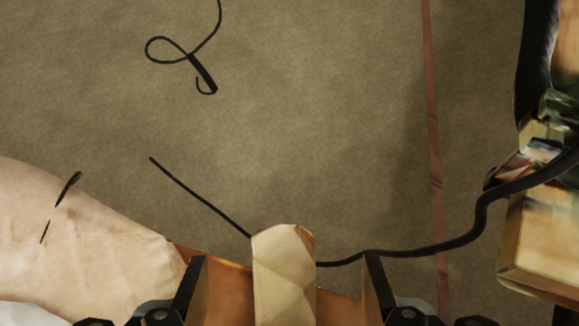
Aligning with the pale chunk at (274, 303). Lateral correction? Vertical correction in cm?
left by 0.6, then down by 4.3
What's the left/right, up/down, in/out move that gets the jaws onto the black cord at (534, 178) in cm?
right by 15.1, then up by 0.5, then forward by 9.8
Measure the sideways offset of the spot at pixel (536, 95) from the jaws. Use cm.
right by 17.5
